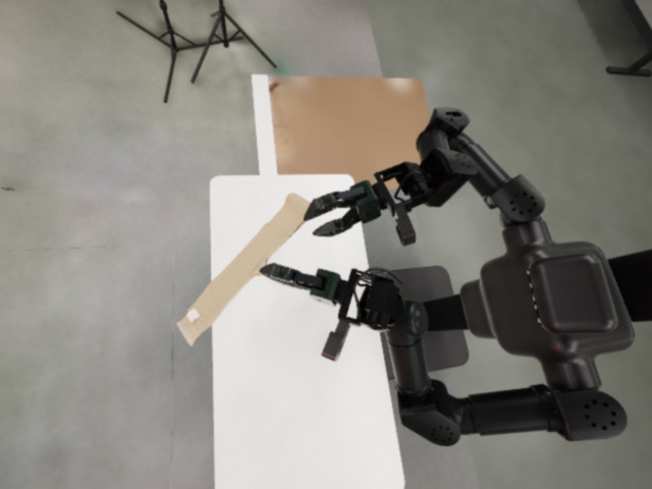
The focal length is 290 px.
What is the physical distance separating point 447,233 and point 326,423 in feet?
5.59

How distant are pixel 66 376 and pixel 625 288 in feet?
7.50

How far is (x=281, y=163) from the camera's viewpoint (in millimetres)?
2150

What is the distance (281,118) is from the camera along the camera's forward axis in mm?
2267

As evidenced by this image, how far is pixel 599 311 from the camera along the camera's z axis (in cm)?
51.9

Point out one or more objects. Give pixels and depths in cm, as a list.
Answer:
- brown towel [253,259]: 66.4 cm

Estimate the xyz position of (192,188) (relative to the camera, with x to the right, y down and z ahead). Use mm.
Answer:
(-891, -370, 1969)

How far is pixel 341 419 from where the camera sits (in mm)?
1005

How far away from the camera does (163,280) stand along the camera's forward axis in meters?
1.77

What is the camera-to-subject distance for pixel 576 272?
545 millimetres

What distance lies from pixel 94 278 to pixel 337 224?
5.596ft

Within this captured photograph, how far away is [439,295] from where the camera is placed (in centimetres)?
173.3

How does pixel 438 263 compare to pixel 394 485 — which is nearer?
pixel 394 485

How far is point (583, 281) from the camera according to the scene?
1.762 ft

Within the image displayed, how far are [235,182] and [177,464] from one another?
1.47m

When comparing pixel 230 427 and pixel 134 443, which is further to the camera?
pixel 134 443

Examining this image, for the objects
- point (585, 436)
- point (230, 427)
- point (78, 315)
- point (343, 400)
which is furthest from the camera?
point (78, 315)

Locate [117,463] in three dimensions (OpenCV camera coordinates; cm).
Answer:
(-103.5, 108.6, 147.5)
